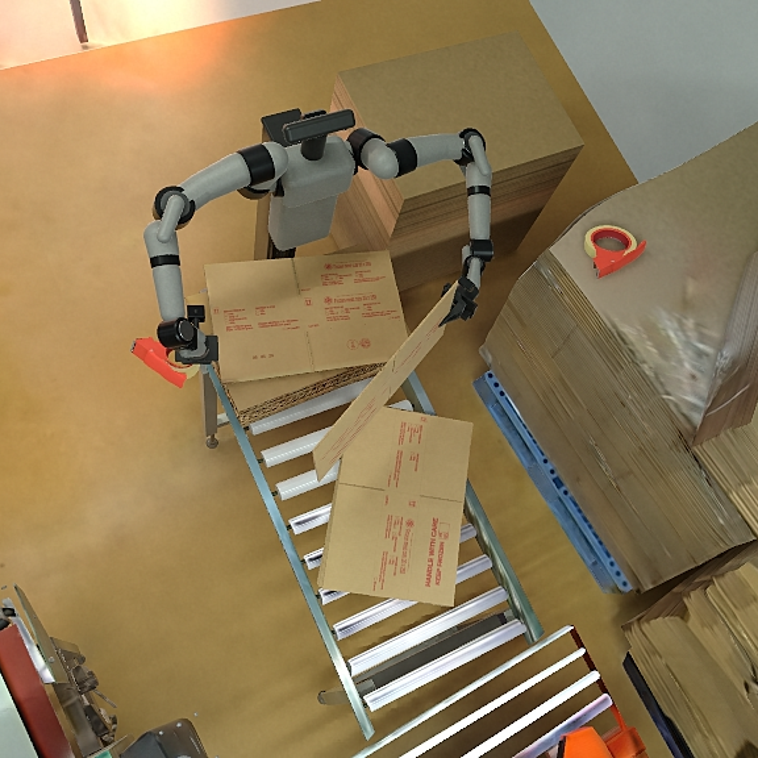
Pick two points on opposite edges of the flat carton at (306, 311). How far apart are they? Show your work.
Actual size ~ 52.9 cm
Opposite edges: (211, 325), (399, 299)
Size in pixels = sqrt((399 - 211)**2 + (325 - 299)**2) = 190 px
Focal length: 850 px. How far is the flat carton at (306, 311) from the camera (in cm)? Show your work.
Distance from the camera = focal length * actual size / size in pixels = 850 * 52.9 / 190 = 236.7 cm
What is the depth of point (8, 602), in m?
2.105
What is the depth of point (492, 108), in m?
2.998
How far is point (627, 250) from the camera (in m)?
2.539
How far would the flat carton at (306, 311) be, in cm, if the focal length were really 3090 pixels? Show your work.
Distance from the camera = focal length * actual size / size in pixels = 3090 * 52.9 / 190 = 860.3 cm
